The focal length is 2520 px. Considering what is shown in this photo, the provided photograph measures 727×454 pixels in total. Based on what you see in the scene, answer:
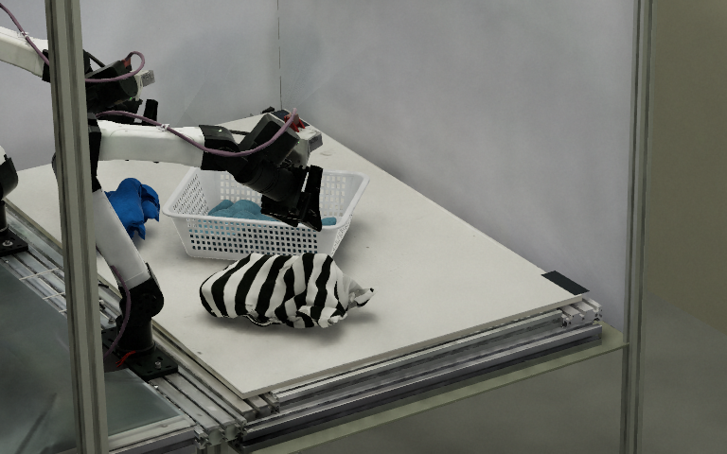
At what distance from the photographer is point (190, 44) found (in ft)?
17.596

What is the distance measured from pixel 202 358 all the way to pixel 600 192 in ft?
2.583

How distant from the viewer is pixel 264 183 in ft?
14.119

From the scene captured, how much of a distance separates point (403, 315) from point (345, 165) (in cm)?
70.5

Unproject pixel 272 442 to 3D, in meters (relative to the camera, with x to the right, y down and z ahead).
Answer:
(-0.154, 0.363, 4.247)

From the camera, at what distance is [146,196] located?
4.831m

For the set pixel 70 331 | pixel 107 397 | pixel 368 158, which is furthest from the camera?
pixel 368 158

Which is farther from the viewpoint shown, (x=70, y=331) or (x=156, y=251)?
(x=156, y=251)

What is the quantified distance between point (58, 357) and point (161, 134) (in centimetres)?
45.6

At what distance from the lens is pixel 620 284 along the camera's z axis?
180.03 inches

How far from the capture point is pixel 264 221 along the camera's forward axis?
15.265 ft

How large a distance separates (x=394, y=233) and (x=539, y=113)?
0.393m

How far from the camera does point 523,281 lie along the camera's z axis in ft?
15.245

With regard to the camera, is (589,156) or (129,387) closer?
(129,387)

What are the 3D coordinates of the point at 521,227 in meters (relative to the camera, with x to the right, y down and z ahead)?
(0.301, 0.001, 4.817)

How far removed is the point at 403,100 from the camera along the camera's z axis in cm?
508.3

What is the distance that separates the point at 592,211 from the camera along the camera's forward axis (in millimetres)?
4595
